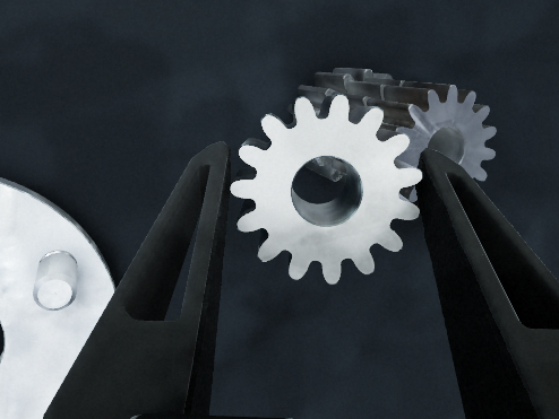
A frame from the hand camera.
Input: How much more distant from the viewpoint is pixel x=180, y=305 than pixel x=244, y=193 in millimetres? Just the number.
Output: 129
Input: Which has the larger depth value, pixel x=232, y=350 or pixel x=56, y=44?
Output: pixel x=232, y=350
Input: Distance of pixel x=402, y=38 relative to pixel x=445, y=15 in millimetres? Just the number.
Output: 27
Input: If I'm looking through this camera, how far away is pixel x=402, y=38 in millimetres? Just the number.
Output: 241
